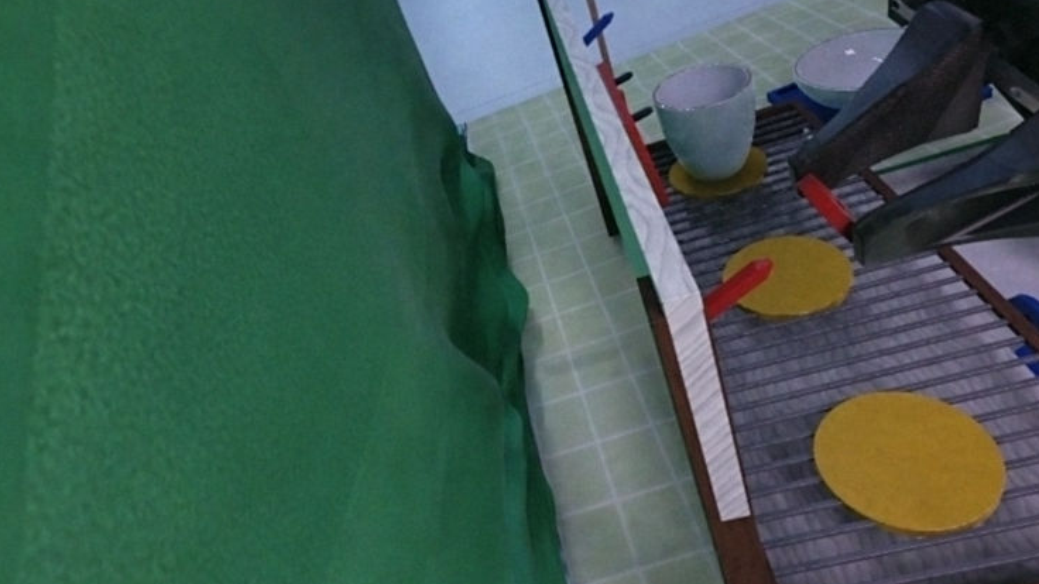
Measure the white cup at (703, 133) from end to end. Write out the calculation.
Actual size ≈ 9.1 cm
Endpoints: (703, 65), (703, 180)
Size in pixels = 180 - 65 = 115 px
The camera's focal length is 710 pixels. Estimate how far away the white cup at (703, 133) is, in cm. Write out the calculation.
Depth = focal length × actual size / size in pixels = 710 × 9.1 / 115 = 56.2 cm
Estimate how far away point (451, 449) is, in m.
0.325
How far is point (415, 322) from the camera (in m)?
0.350
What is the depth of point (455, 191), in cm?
69.0
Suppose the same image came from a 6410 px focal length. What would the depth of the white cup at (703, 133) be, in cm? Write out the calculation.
Depth = focal length × actual size / size in pixels = 6410 × 9.1 / 115 = 507.2 cm
